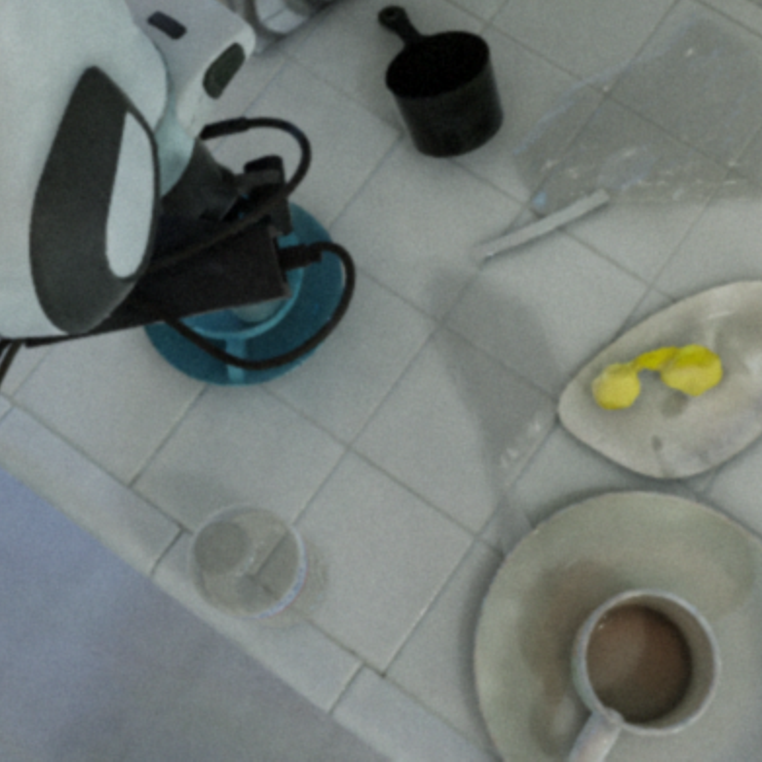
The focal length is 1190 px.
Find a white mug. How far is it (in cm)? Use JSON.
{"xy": [653, 683], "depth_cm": 78.2}
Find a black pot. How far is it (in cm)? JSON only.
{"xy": [435, 69], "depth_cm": 89.7}
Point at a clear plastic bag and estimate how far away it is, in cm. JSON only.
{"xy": [688, 145], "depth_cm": 89.5}
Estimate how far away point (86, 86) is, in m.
0.48
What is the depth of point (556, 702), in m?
0.79
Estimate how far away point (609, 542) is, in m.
0.81
